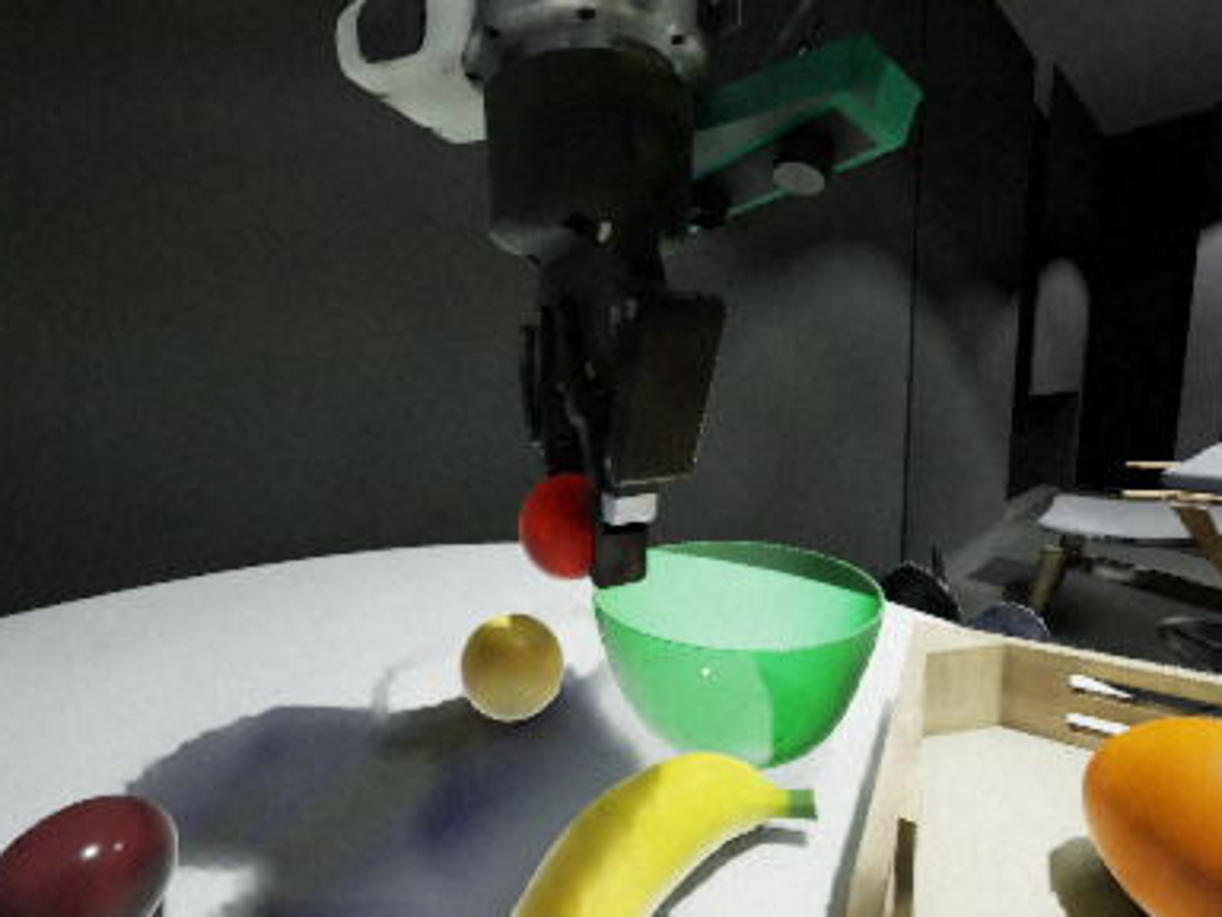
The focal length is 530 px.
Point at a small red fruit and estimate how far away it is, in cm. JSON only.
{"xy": [542, 539], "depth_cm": 18.9}
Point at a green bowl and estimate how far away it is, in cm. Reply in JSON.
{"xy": [695, 673], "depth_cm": 21.8}
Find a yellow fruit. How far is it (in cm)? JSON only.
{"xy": [523, 673], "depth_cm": 28.4}
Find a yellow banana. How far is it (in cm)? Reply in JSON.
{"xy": [704, 813], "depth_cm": 19.3}
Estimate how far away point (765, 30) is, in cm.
134.8
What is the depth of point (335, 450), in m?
0.79
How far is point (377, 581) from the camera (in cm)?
53.9
